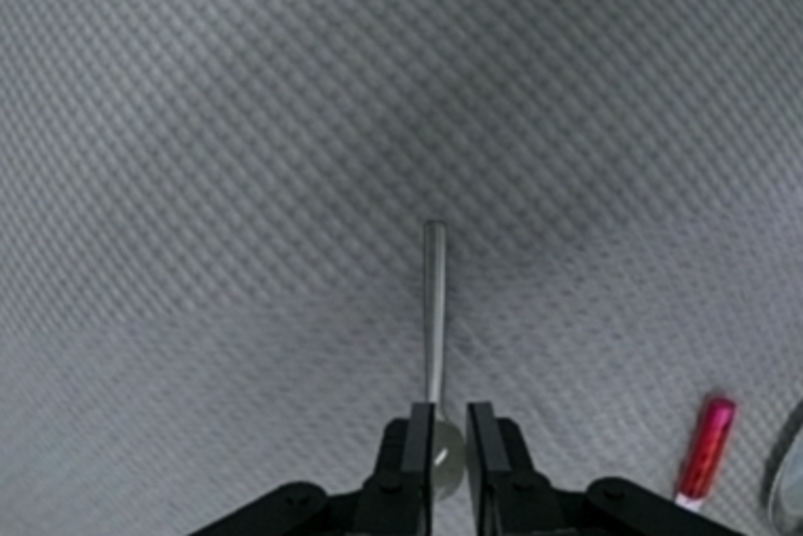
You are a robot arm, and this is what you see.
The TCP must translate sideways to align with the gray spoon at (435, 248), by 5 mm to the left.
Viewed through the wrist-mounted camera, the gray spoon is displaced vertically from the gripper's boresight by 43 mm up.
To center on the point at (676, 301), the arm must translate right.
